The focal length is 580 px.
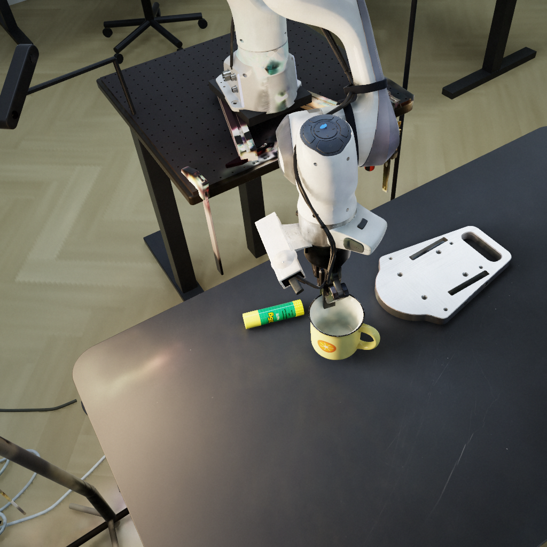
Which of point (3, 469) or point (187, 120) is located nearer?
point (187, 120)

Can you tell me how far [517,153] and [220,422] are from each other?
0.97 metres

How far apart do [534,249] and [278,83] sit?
65.2 centimetres

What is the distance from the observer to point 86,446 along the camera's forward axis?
5.789 ft

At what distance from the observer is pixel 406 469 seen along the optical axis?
0.90 meters

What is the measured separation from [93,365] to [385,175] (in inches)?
34.34

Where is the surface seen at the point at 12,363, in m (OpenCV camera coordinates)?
(-0.899, 0.309, 1.989)

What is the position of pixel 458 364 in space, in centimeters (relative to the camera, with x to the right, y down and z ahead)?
(32.5, 16.1, 102.0)

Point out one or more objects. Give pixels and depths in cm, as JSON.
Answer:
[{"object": "yellow cup", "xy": [344, 338], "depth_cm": 96.3}]

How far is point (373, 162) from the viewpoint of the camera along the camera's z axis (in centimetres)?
86.9

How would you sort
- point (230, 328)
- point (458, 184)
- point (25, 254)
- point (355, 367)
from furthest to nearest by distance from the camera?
point (25, 254) → point (458, 184) → point (230, 328) → point (355, 367)

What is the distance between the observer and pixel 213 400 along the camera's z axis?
100.6 centimetres

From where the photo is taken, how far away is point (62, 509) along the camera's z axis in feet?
5.38

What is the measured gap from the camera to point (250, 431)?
962 millimetres

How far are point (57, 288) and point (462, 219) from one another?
1.57 m

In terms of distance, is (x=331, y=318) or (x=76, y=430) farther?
(x=76, y=430)

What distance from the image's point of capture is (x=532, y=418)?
0.94 meters

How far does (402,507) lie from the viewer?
0.86 meters
